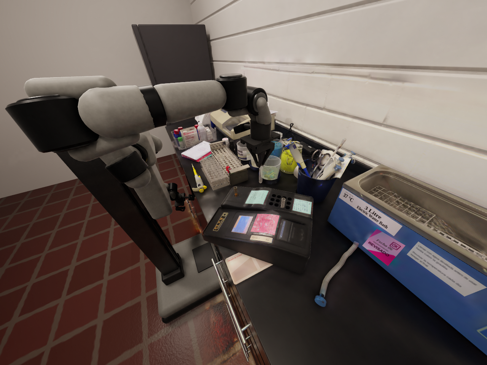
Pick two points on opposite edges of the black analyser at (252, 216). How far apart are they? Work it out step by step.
True span ≈ 31.9 cm
Opposite edges: (220, 205), (311, 237)
Span in pixels = √((311 - 220)² + (237 - 205)²) = 96 px
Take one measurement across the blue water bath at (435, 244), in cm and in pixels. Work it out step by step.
True span ≈ 25.8 cm
Opposite edges: (402, 284), (471, 202)
Span in pixels = √((471 - 402)² + (284 - 202)²) = 107 px
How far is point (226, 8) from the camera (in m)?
1.38
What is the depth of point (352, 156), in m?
0.82
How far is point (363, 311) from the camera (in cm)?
38.9
